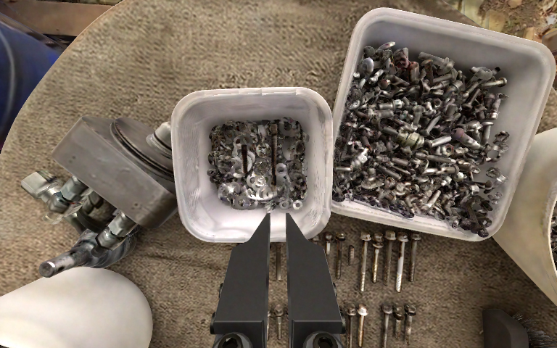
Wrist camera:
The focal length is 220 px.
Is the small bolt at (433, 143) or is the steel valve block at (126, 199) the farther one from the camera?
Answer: The small bolt.
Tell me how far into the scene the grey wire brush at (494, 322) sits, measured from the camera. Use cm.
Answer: 20.8 centimeters.
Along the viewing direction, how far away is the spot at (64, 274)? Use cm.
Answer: 19.4 centimeters.
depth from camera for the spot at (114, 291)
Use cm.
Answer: 19.2 centimeters.
